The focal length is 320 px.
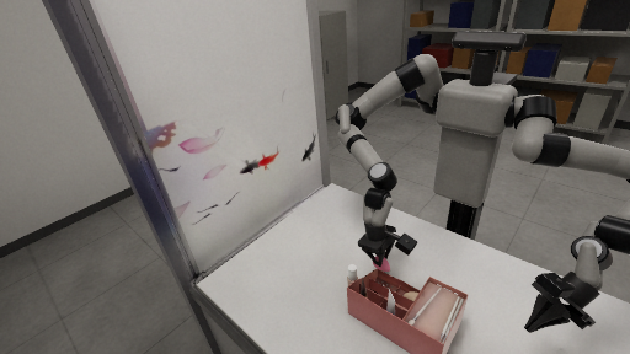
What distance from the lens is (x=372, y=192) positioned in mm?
827

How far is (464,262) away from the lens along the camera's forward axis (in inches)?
39.80

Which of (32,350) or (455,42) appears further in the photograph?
(32,350)

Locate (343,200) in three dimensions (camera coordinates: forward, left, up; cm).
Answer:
(133.9, -12.3, -10.2)

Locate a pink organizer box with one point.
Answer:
(366, 312)

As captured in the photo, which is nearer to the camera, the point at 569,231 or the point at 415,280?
the point at 415,280

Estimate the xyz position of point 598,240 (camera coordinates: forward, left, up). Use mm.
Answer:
(616, -553, -124)

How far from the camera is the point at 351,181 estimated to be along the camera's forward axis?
9.156ft

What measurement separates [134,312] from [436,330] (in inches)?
69.91

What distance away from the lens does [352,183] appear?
2.757 meters

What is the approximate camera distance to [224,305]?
3.129 feet

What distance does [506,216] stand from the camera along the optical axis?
2237 mm

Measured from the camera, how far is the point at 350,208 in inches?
50.93

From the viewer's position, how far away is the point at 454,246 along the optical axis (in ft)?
3.515

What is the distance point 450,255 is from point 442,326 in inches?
13.60

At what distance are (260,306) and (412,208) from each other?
1731 millimetres

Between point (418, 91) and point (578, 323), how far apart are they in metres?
0.708

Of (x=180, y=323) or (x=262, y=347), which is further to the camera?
(x=180, y=323)
